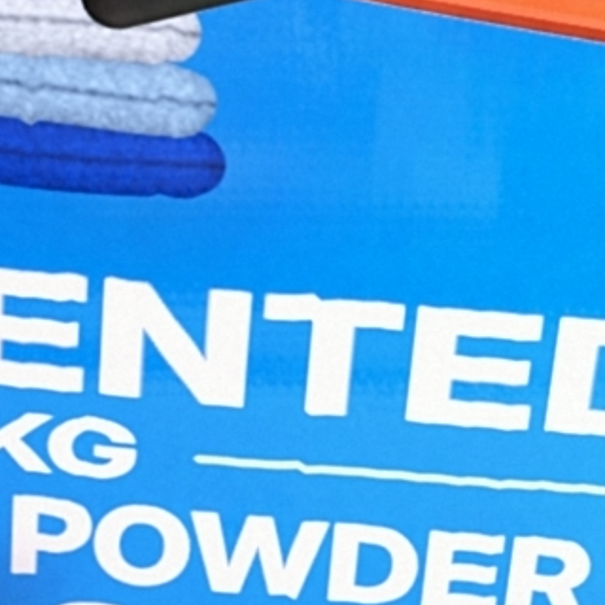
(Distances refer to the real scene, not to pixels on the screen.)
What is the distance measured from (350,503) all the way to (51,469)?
48 mm

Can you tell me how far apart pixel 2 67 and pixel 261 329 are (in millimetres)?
60

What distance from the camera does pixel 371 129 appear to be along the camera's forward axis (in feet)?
1.79

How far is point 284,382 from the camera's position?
0.57 meters

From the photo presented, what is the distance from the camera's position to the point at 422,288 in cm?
56.3

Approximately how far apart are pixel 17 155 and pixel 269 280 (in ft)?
0.14

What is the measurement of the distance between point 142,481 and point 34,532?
0.02 m

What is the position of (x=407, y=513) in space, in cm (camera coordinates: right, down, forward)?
(1.7, 3.4, 59.0)

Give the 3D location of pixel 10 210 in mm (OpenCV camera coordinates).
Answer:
(-44, -14, 558)

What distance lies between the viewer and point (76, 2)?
536mm

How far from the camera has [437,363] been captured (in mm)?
572

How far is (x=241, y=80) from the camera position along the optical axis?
1.780 ft

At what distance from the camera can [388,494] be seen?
1.927 ft

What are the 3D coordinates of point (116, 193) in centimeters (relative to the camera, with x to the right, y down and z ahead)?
(-2.8, -1.6, 55.5)

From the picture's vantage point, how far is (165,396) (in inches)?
22.74

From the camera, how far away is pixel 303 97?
0.54 meters
